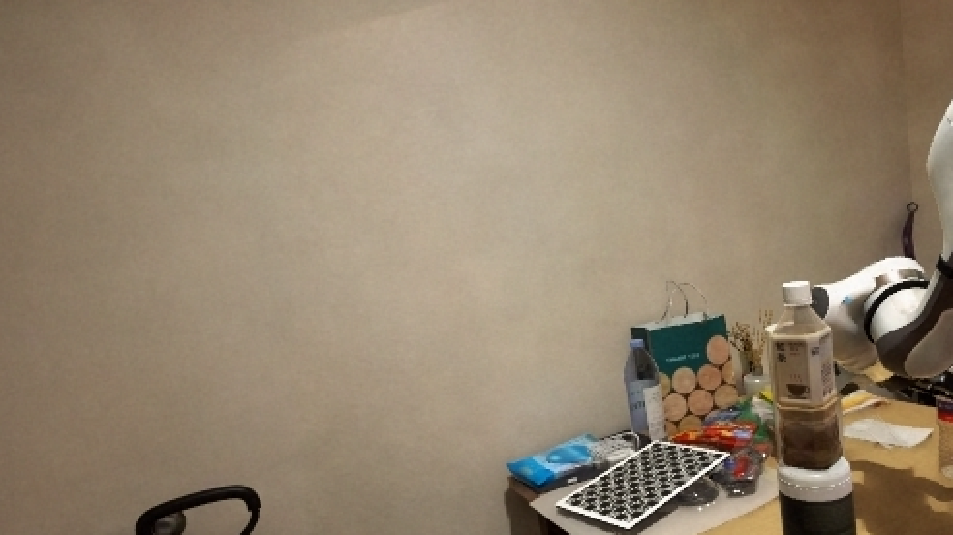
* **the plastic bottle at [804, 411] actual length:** 193 mm
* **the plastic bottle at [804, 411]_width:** 67 mm
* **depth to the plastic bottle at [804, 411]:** 732 mm
